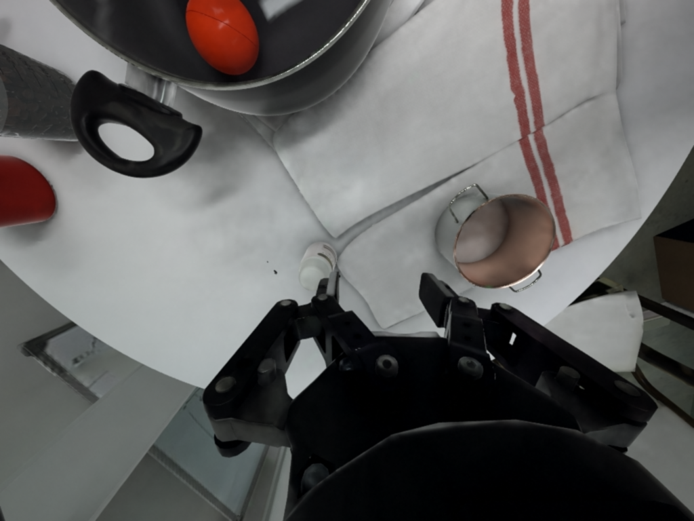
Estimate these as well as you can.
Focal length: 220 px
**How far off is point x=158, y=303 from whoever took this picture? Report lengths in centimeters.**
32.7 centimeters

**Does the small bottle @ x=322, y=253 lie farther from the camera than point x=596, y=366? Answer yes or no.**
Yes

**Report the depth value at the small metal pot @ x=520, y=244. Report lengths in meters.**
0.246 meters

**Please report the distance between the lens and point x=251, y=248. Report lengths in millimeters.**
294 millimeters

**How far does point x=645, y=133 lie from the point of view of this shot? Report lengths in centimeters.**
23.8 centimeters

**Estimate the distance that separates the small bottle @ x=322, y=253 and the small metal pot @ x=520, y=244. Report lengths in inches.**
8.8 inches

